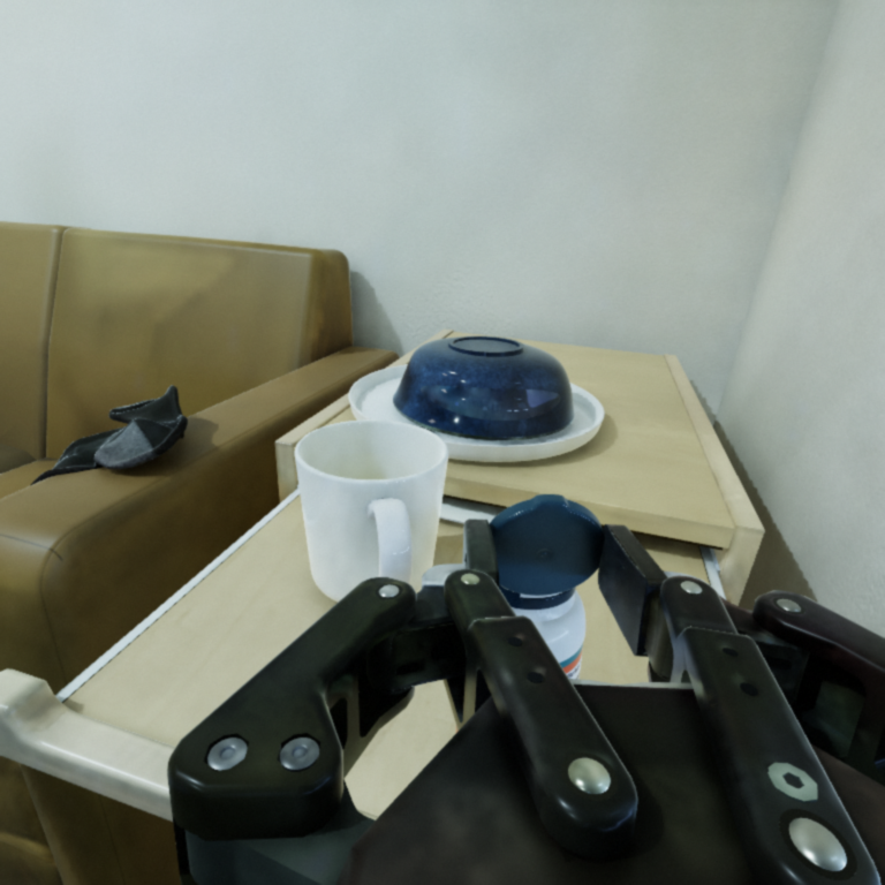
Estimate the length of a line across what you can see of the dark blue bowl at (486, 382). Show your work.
Real size ≈ 17.0 cm
Edge pixels: (397, 388), (571, 388)
Size in the image = 571 − 397 = 174 px
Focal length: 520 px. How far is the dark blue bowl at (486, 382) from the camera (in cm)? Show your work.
Depth = focal length × real size ÷ size in the image = 520 × 17.0 ÷ 174 = 50.8 cm
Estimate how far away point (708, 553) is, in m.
0.41
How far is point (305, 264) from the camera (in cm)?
86.2
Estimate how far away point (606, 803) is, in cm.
6.1
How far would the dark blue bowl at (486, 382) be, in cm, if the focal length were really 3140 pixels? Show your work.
Depth = focal length × real size ÷ size in the image = 3140 × 17.0 ÷ 174 = 306.8 cm
